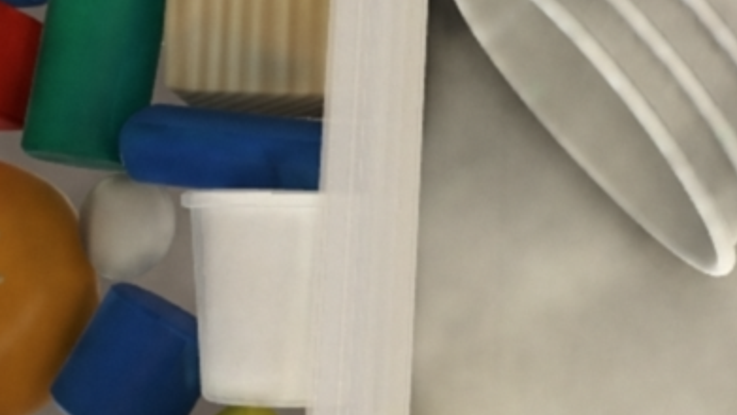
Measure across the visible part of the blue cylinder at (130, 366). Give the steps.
Physical size ≈ 3.1 cm
Edges: (81, 337), (194, 405)
Apparent size = √((194 - 81)² + (405 - 337)²) = 132 px
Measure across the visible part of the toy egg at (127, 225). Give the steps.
Physical size ≈ 2.4 cm
Edges: (79, 225), (175, 225)
Apparent size = 175 - 79 = 96 px
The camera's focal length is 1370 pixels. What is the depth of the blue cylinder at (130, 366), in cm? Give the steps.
Depth = focal length · physical size / apparent size = 1370 · 3.1 / 132 = 32.2 cm
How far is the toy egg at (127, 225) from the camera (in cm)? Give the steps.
Depth = focal length · physical size / apparent size = 1370 · 2.4 / 96 = 34.2 cm
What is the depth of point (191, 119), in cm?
32.9
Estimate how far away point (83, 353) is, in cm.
31.6
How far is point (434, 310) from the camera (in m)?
0.333
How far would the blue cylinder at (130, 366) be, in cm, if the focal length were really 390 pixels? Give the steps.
Depth = focal length · physical size / apparent size = 390 · 3.1 / 132 = 9.2 cm
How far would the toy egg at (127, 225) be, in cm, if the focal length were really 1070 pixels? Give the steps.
Depth = focal length · physical size / apparent size = 1070 · 2.4 / 96 = 26.8 cm
